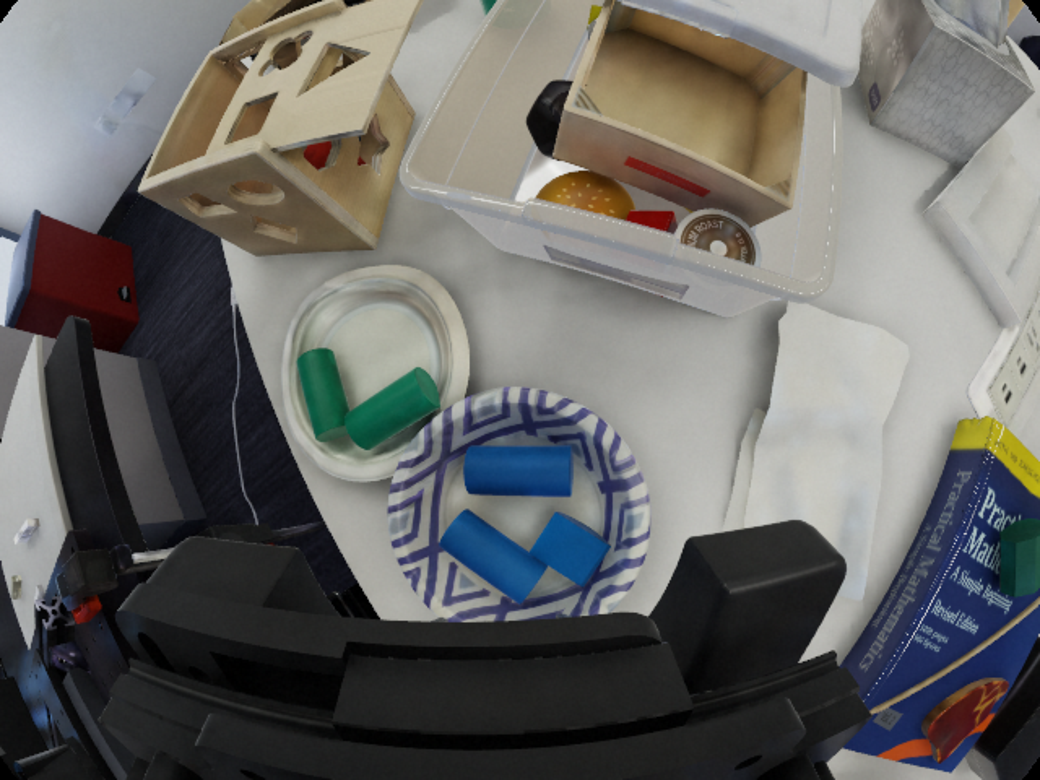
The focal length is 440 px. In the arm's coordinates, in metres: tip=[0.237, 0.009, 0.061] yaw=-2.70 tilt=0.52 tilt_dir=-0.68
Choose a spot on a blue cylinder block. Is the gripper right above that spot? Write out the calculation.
Blue cylinder block: pixel (533, 463)
Where the gripper would land: (543, 556)
Gap right in the picture ≈ -0.002 m
Gap up in the picture ≈ 0.056 m
Picture right, in the arm's axes = (cos(yaw), sin(yaw)) = (cos(-2.70), sin(-2.70)) = (-0.904, -0.427)
Picture up, in the arm's axes = (-sin(yaw), cos(yaw)) = (0.427, -0.904)
Move = gap right · picture right + gap up · picture up = -0.002 · (-0.904, -0.427) + 0.056 · (0.427, -0.904) = (0.026, -0.050) m
Goal = tip + move = (0.237, 0.009) + (0.026, -0.050) = (0.263, -0.041) m
Length of the move = √(0.026² + (-0.050)²) = 0.056 m
Lined up (within 0.02 m)? 0.056 ≥ 0.02, so no
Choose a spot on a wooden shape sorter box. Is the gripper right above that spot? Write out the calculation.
Wooden shape sorter box: pixel (213, 156)
Where the gripper would land: (543, 556)
Gap right in the picture ≈ -0.159 m
Gap up in the picture ≈ 0.227 m
Picture right, in the arm's axes = (cos(yaw), sin(yaw)) = (cos(-2.70), sin(-2.70)) = (-0.904, -0.427)
Picture up, in the arm's axes = (-sin(yaw), cos(yaw)) = (0.427, -0.904)
Move = gap right · picture right + gap up · picture up = -0.159 · (-0.904, -0.427) + 0.227 · (0.427, -0.904) = (0.241, -0.137) m
Goal = tip + move = (0.237, 0.009) + (0.241, -0.137) = (0.478, -0.128) m
Length of the move = √(0.241² + (-0.137)²) = 0.277 m
Lined up (within 0.02 m)? 0.277 ≥ 0.02, so no
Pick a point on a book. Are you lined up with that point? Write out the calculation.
Book: pixel (966, 507)
Where the gripper would land: (543, 556)
Gap right in the picture ≈ 0.279 m
Gap up in the picture ≈ 0.003 m
Picture right, in the arm's axes = (cos(yaw), sin(yaw)) = (cos(-2.70), sin(-2.70)) = (-0.904, -0.427)
Picture up, in the arm's axes = (-sin(yaw), cos(yaw)) = (0.427, -0.904)
Move = gap right · picture right + gap up · picture up = 0.279 · (-0.904, -0.427) + 0.003 · (0.427, -0.904) = (-0.251, -0.122) m
Goal = tip + move = (0.237, 0.009) + (-0.251, -0.122) = (-0.014, -0.113) m
Length of the move = √((-0.251)² + (-0.122)²) = 0.279 m
Lined up (within 0.02 m)? 0.279 ≥ 0.02, so no
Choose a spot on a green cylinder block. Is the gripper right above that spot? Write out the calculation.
Green cylinder block: pixel (322, 368)
Where the gripper would land: (543, 556)
Gap right in the picture ≈ -0.147 m
Gap up in the picture ≈ 0.122 m
Picture right, in the arm's axes = (cos(yaw), sin(yaw)) = (cos(-2.70), sin(-2.70)) = (-0.904, -0.427)
Picture up, in the arm's axes = (-sin(yaw), cos(yaw)) = (0.427, -0.904)
Move = gap right · picture right + gap up · picture up = -0.147 · (-0.904, -0.427) + 0.122 · (0.427, -0.904) = (0.185, -0.048) m
Goal = tip + move = (0.237, 0.009) + (0.185, -0.048) = (0.422, -0.039) m
Length of the move = √(0.185² + (-0.048)²) = 0.191 m
Lined up (within 0.02 m)? 0.191 ≥ 0.02, so no
